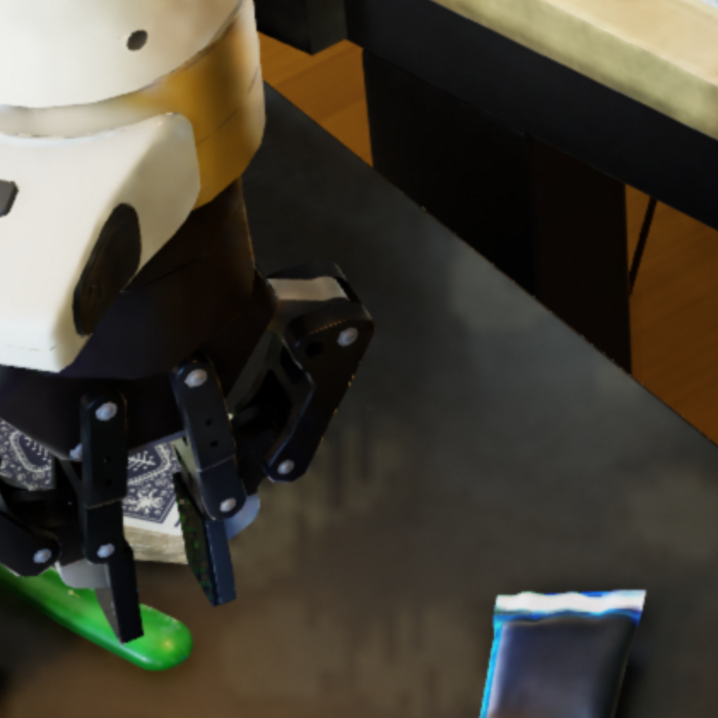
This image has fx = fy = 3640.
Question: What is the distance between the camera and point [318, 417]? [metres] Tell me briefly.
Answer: Maybe 1.004 metres.

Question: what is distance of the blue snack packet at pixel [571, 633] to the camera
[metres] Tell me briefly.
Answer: Roughly 1.177 metres.

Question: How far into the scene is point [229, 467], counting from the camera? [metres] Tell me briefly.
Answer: Somewhere near 1.001 metres.

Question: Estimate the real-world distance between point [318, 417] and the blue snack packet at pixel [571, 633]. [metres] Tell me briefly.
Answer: Estimated: 0.204 metres.

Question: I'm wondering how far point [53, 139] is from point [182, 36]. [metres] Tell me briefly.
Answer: Best guess: 0.039 metres.

